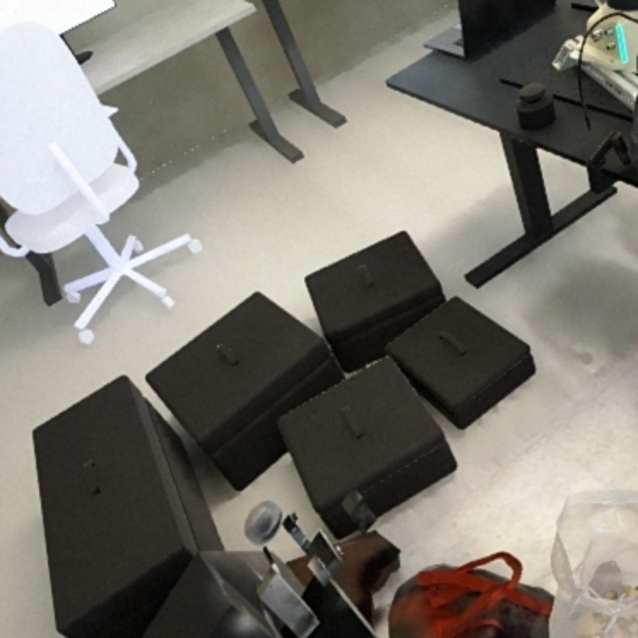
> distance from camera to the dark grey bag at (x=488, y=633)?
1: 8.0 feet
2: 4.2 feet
2
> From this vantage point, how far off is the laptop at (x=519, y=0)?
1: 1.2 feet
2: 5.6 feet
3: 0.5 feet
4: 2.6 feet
2
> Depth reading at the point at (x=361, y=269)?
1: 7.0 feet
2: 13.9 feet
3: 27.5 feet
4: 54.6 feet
1
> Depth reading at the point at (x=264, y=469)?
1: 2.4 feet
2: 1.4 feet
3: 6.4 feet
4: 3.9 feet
3
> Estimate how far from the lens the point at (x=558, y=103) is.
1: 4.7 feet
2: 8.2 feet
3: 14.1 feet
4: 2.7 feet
1
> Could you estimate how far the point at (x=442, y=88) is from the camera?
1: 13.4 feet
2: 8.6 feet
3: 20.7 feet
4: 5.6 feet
4
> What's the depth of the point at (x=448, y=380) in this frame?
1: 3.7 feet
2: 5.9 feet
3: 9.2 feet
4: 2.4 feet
2
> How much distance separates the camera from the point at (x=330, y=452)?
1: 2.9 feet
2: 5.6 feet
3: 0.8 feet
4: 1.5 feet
2
